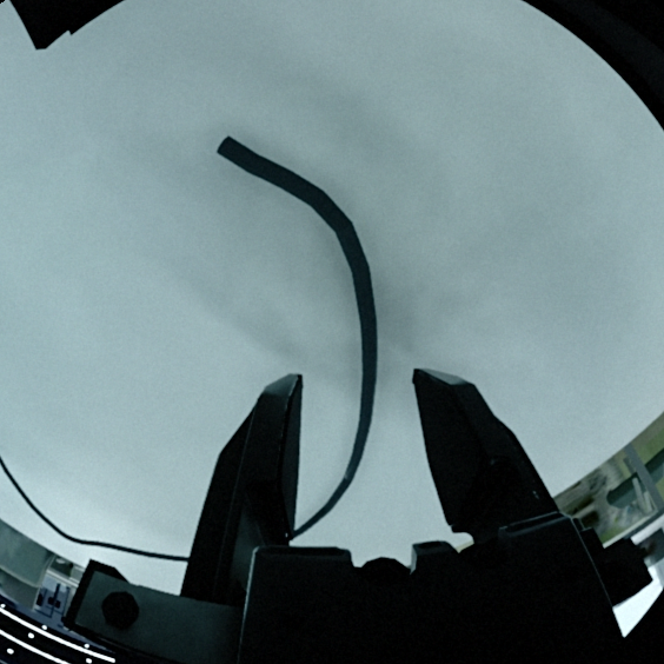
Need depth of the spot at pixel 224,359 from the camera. The scene depth at the spot at pixel 224,359 is 114 millimetres.
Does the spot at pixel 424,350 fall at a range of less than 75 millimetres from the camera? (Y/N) N
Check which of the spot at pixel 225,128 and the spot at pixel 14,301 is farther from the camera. Between the spot at pixel 225,128 and the spot at pixel 14,301, the greater distance from the camera belongs to the spot at pixel 14,301.
